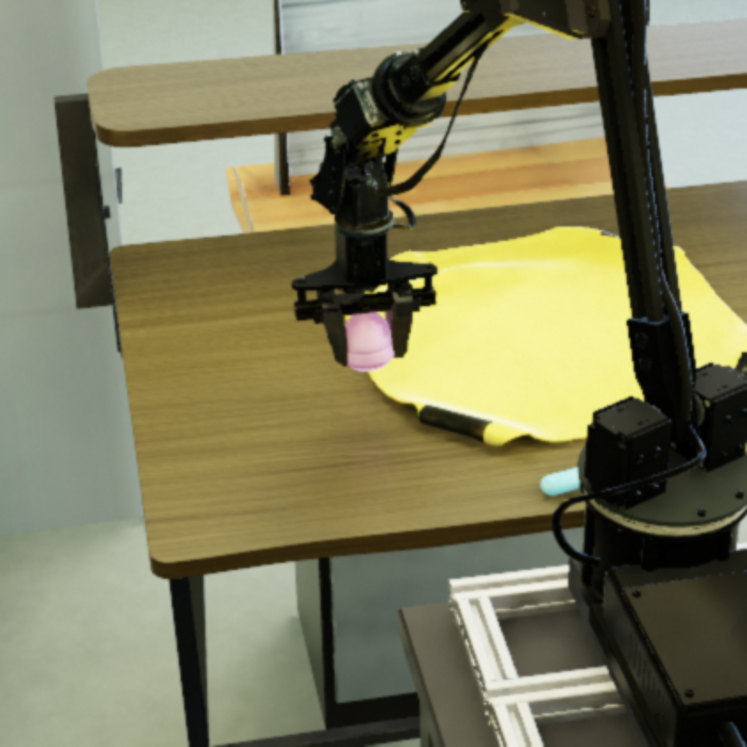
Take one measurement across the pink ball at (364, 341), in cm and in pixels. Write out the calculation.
True size ≈ 3.1 cm
Edge pixels: (347, 342), (391, 340)
Size in the image = √((391 - 347)² + (342 - 340)²) = 44 px
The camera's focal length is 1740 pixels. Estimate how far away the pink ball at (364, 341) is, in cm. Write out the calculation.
Depth = focal length · true size / size in the image = 1740 · 3.1 / 44 = 122.6 cm
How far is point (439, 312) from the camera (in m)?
1.372
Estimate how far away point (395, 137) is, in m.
1.114
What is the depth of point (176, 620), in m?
1.319
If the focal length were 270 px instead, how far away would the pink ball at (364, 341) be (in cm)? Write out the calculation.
Depth = focal length · true size / size in the image = 270 · 3.1 / 44 = 19.0 cm
